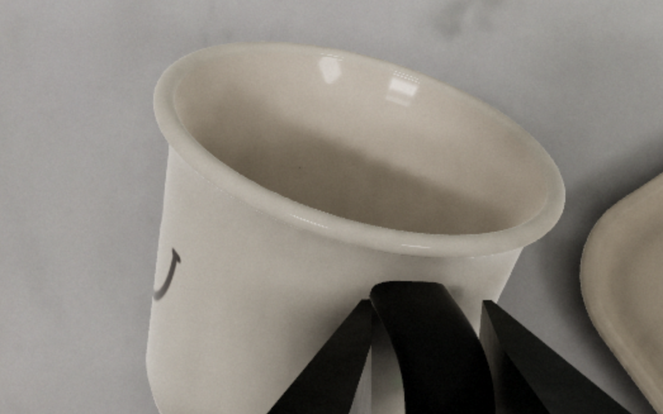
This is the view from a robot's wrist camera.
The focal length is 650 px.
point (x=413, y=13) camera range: 8.7 in
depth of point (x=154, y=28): 8.9 in
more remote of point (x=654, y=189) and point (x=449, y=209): point (x=654, y=189)
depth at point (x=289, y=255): 4.0 in
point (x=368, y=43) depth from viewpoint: 8.6 in
